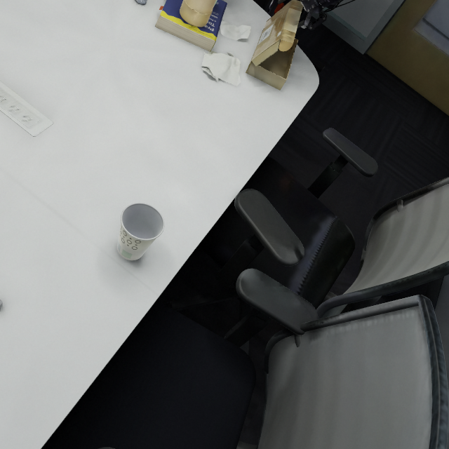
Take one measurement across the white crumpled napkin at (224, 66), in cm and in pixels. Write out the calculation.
Physical span ~ 12.3 cm
Edge pixels: (202, 61), (239, 70)
Span in pixels = sqrt((239 - 202)**2 + (70 - 61)**2) = 38 px
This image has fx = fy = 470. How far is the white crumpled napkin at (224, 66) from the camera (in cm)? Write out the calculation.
Depth = focal length * physical span / span in pixels = 470 * 12.3 / 38 = 152.1 cm
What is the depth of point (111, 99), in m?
1.232
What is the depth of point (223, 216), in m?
1.437
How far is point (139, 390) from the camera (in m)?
1.149
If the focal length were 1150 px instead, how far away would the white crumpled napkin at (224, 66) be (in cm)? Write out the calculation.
Depth = focal length * physical span / span in pixels = 1150 * 12.3 / 38 = 372.2 cm
